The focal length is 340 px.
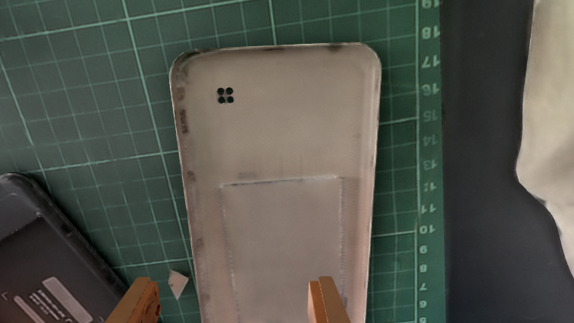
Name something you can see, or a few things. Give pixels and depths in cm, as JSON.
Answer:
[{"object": "paper scrap", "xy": [175, 280], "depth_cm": 15.1}, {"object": "phone back cover", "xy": [256, 213], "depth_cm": 14.3}]

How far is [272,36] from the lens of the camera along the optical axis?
0.409 ft

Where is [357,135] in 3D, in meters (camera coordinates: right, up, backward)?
(0.027, 0.010, -0.135)

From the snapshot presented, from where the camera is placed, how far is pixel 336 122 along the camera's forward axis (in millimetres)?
133

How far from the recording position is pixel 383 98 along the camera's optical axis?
0.133 meters

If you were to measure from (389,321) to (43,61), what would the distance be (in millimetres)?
185

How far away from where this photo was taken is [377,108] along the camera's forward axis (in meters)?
0.127

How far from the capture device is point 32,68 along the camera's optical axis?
0.407 feet

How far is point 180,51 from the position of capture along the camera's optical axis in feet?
0.409

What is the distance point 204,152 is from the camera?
5.28 inches

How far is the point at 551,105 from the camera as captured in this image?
0.130m

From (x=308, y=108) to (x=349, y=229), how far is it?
55mm

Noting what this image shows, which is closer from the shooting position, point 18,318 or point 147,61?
point 147,61

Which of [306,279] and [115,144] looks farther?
[306,279]

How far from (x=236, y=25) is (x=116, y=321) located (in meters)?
0.101

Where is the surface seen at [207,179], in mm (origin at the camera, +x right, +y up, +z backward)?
(-32, -7, -138)

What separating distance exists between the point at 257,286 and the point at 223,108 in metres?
0.081
